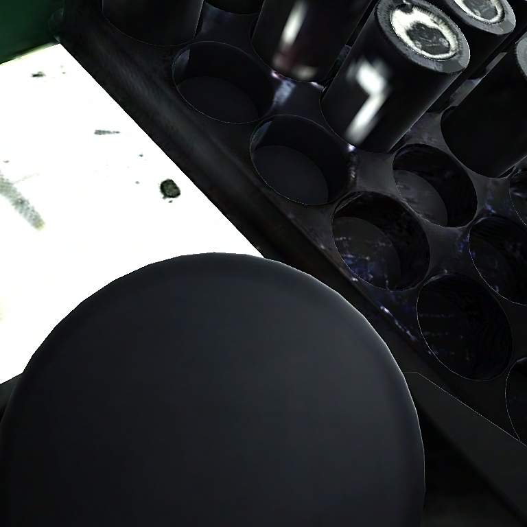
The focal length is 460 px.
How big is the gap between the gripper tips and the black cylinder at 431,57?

It's 9.4 in.

